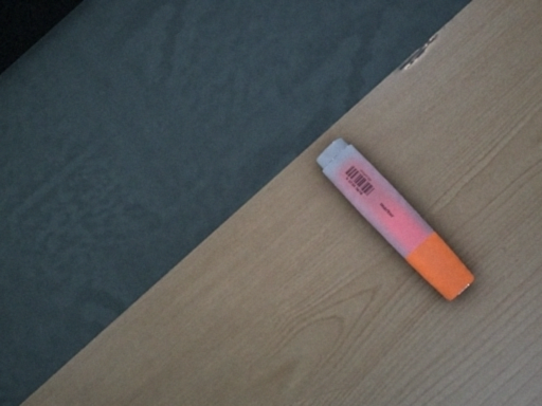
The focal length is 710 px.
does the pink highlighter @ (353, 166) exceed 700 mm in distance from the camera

no

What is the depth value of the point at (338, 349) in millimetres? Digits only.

449

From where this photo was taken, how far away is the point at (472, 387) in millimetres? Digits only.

435

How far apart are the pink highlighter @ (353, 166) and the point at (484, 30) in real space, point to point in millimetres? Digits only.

127

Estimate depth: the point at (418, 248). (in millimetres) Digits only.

436

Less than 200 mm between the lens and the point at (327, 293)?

no

